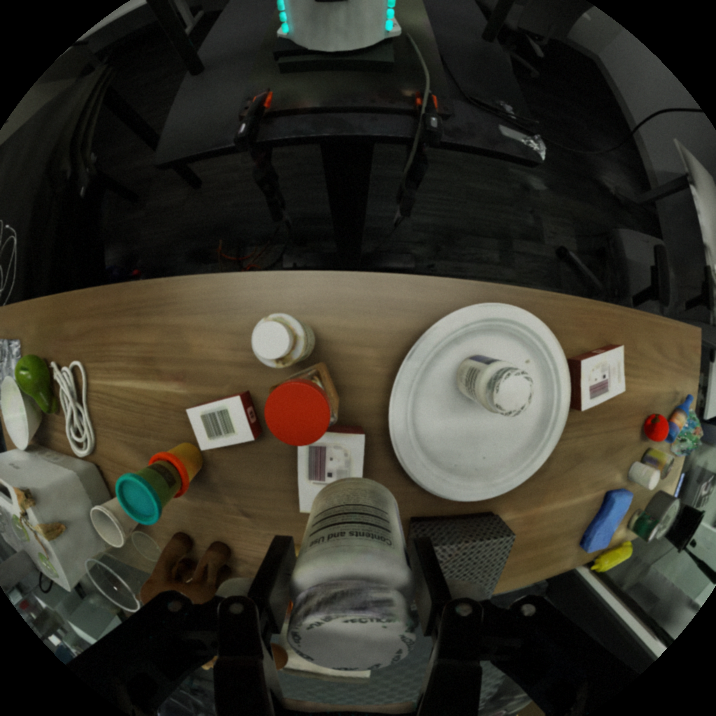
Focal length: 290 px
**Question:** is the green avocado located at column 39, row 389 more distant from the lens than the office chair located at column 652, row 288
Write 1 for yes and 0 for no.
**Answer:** 0

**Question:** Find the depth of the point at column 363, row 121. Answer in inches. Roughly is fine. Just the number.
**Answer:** 12

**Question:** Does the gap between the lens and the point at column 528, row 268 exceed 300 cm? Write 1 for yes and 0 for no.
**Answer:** 0

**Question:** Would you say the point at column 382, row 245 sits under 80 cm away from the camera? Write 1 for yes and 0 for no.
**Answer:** 0

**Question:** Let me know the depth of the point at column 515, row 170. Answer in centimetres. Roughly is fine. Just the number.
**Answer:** 130

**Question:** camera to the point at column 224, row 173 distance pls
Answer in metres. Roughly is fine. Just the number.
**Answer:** 1.26

